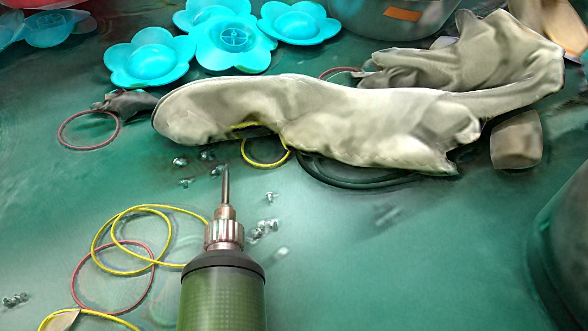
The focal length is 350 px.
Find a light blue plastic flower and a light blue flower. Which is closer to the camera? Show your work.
Light blue plastic flower: at (172, 58), depth ≈ 28.5 cm
Light blue flower: at (274, 17), depth ≈ 33.0 cm
Compare the depths: 28.5 < 33.0
Closer: light blue plastic flower
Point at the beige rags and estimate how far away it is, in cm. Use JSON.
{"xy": [495, 70], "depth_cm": 23.9}
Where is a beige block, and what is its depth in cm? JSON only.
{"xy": [518, 146], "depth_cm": 21.7}
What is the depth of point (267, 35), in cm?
30.4
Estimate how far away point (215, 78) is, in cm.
22.9
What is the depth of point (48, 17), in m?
0.309
